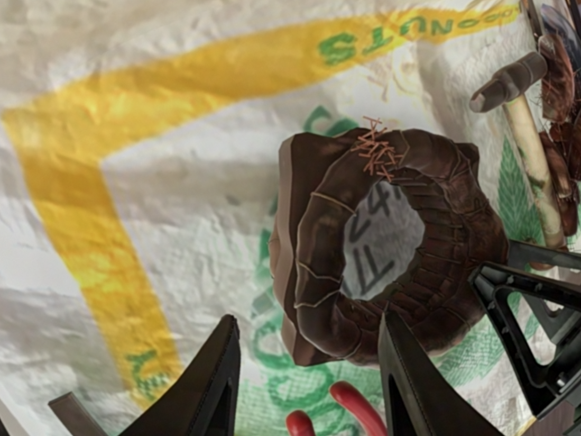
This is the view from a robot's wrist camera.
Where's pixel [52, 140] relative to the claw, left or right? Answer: Left
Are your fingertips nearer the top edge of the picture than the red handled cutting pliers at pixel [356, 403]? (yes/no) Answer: Yes
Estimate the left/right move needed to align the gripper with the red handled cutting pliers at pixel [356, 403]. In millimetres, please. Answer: Right by 26 mm
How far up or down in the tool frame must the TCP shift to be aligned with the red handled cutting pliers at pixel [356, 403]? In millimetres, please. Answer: Down by 110 mm
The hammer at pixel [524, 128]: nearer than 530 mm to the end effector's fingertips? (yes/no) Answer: Yes
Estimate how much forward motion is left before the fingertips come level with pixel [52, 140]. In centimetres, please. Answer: About 6.0 cm
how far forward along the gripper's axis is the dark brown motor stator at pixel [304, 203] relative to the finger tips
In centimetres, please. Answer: About 5.6 cm
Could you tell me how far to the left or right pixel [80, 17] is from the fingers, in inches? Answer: Left by 3.9 in
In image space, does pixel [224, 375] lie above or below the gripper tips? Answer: Below
